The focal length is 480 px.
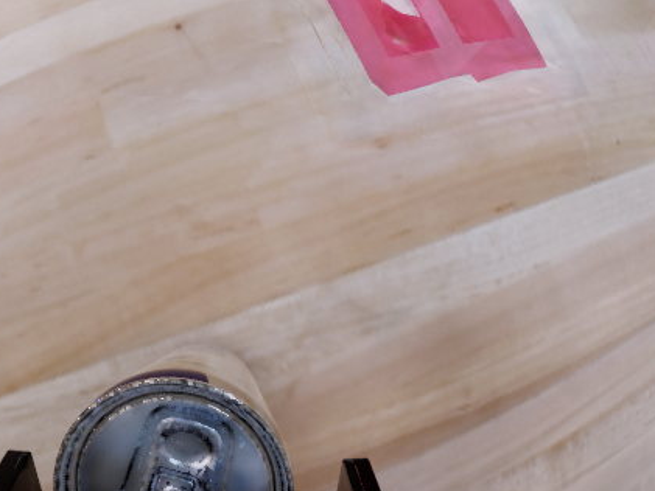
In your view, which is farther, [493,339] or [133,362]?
[493,339]

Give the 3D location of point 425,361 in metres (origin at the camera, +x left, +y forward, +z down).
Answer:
(-0.052, 0.240, 0.058)

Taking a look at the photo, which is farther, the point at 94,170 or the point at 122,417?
the point at 94,170

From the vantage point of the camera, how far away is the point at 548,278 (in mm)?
264

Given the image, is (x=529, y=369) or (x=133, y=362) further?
(x=529, y=369)

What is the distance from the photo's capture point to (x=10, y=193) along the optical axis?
0.684 ft

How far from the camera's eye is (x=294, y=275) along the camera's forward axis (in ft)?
0.76

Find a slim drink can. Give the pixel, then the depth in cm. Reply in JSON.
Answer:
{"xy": [206, 465], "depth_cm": 8.8}

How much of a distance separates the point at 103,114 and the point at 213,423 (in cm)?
19.4

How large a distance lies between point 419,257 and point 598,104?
187mm

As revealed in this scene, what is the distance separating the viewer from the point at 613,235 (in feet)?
0.92

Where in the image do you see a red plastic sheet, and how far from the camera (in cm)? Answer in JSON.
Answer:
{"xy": [514, 48], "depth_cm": 28.4}

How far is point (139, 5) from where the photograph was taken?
24.0 centimetres

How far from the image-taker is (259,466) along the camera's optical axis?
0.301 feet

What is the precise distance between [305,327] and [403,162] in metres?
0.10

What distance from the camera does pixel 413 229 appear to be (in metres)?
0.25

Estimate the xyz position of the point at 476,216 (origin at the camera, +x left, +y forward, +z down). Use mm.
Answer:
(-83, 259, -17)

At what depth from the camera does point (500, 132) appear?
0.892 ft

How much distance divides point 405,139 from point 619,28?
24.3cm
